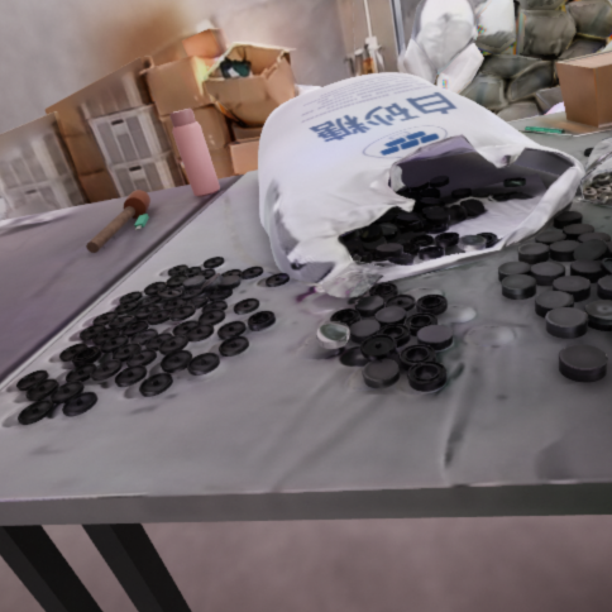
the pink drinking bottle seen at column 187, row 130 rearward offset from the dark grey disc seen at column 373, row 377	82 centimeters.
the white woven sack seen at column 377, row 116 rearward offset from pixel column 559, row 484	61 centimeters.
pixel column 583, row 86 rearward offset from pixel column 197, row 382	48 centimeters.
pixel column 281, row 292 rearward offset from pixel column 154, row 441	21 centimeters.
pixel column 553, row 295 depth value	47 centimeters.
